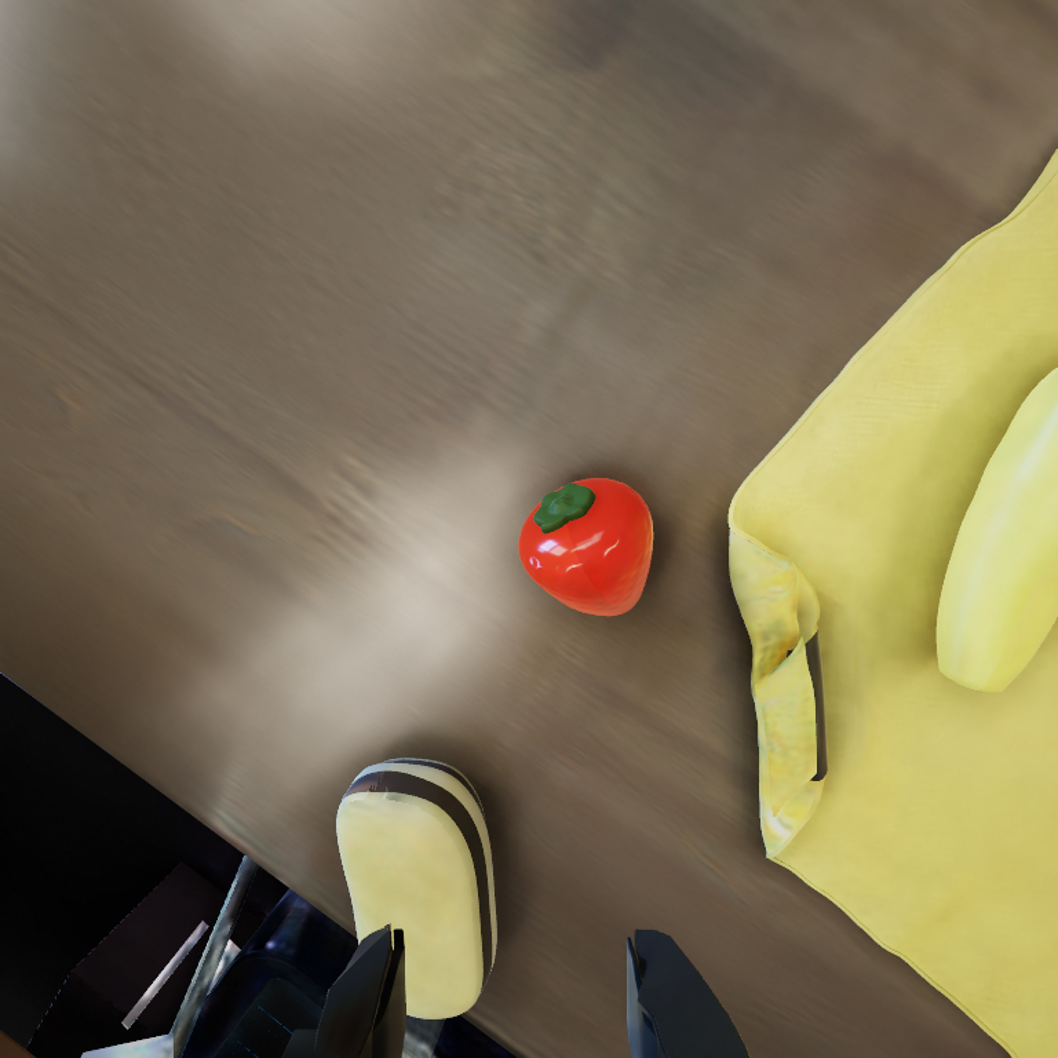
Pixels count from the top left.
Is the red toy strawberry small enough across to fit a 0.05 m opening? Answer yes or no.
Yes.

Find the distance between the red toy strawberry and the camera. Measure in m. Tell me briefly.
In this image, the depth of the red toy strawberry is roughly 0.182 m.

